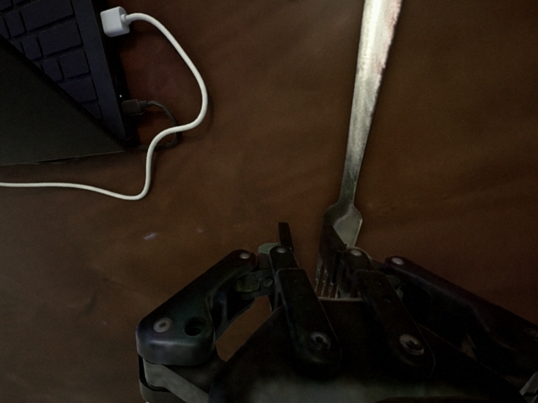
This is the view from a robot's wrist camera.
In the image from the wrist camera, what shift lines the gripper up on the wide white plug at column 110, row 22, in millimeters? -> left 132 millimeters and up 141 millimeters
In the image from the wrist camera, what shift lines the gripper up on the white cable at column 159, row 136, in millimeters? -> left 105 millimeters and up 65 millimeters
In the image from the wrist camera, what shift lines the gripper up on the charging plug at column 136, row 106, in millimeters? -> left 120 millimeters and up 87 millimeters
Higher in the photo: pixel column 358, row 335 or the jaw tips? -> the jaw tips
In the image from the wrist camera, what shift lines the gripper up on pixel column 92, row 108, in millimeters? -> left 158 millimeters and up 86 millimeters
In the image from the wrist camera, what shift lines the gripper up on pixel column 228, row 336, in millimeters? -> left 62 millimeters and down 123 millimeters
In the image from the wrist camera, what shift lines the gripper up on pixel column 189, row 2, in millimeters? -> left 75 millimeters and up 151 millimeters
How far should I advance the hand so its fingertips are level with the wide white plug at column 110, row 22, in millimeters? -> 48 millimeters
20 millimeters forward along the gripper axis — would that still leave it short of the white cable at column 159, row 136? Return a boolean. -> true
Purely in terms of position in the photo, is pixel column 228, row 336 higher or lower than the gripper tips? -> lower
